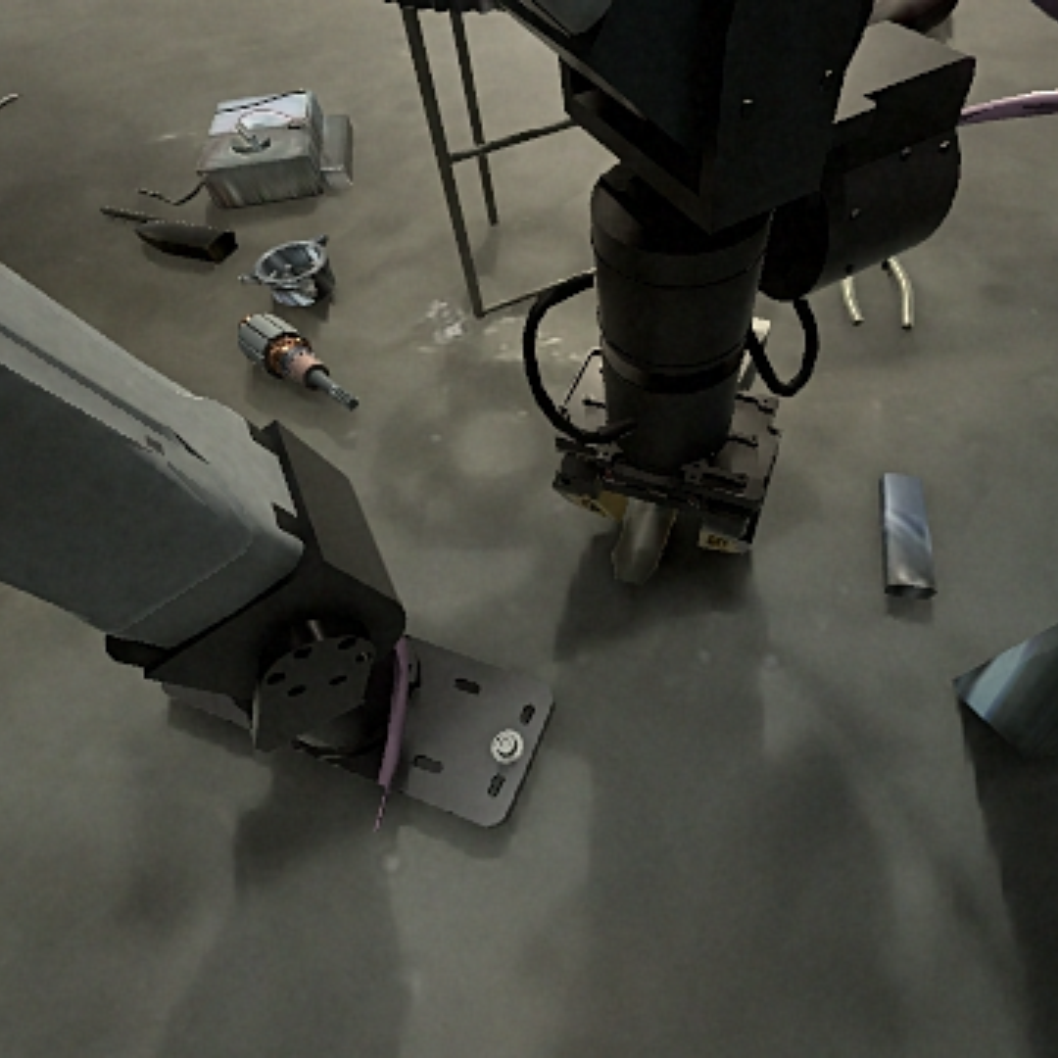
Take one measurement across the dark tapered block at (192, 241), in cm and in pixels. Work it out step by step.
Physical size: about 9.6 cm
Edges: (135, 231), (236, 249)
Apparent size = sqrt((236 - 135)^2 + (249 - 231)^2) = 103 px
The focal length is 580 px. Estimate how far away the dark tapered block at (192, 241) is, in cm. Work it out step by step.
Depth = focal length * physical size / apparent size = 580 * 9.6 / 103 = 54.1 cm
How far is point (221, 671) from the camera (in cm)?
18.5
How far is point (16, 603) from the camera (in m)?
0.343
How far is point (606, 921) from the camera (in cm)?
25.2
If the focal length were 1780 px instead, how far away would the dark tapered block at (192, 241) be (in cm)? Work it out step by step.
Depth = focal length * physical size / apparent size = 1780 * 9.6 / 103 = 165.9 cm
